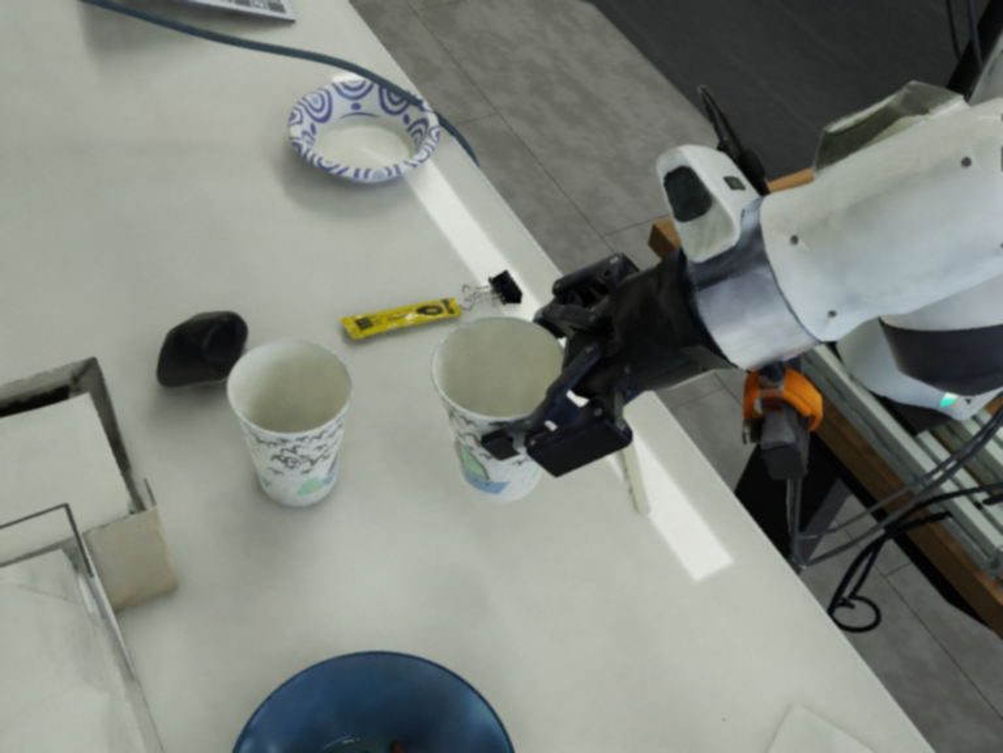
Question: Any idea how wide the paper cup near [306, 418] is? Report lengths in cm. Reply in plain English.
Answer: Best guess: 8.1 cm.

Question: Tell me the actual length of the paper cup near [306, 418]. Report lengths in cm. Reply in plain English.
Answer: My estimate is 12.5 cm.

